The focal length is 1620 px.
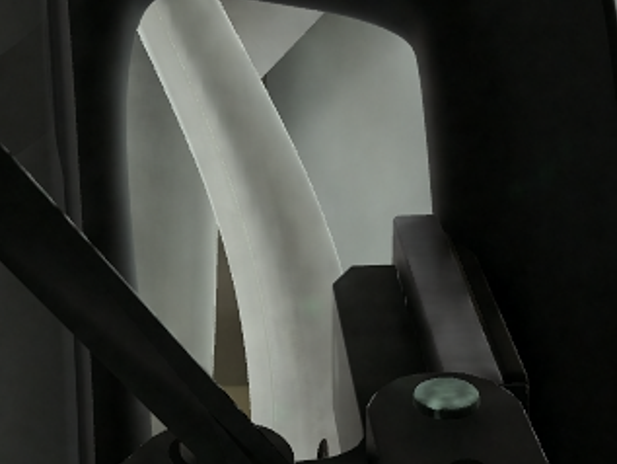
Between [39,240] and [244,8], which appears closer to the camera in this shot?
[39,240]

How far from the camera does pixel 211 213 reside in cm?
40.7

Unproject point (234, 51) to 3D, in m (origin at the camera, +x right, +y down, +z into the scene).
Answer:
(-0.017, -0.041, 0.368)

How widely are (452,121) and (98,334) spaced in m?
0.110

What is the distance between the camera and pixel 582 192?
0.155 m

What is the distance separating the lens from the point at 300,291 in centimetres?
33.4

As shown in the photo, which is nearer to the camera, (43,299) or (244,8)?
(43,299)

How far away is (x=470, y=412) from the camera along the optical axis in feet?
0.408

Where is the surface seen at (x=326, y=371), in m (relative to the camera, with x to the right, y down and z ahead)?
(0.004, 0.028, 0.330)

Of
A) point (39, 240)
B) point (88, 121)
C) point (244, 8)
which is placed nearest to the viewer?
point (39, 240)

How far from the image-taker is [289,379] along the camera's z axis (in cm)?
32.6

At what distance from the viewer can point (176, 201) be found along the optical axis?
385mm

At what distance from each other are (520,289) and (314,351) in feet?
0.587

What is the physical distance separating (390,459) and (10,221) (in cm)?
7.1

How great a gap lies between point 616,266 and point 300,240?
7.49 inches

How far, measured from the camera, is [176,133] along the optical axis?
15.29 inches

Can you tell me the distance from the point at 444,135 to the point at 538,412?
0.031 metres

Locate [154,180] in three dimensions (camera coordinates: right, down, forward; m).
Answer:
(-0.036, -0.012, 0.378)

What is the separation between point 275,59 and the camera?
57.9cm

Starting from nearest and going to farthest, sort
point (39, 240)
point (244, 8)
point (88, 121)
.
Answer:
point (39, 240) → point (88, 121) → point (244, 8)

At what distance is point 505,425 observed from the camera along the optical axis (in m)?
0.123
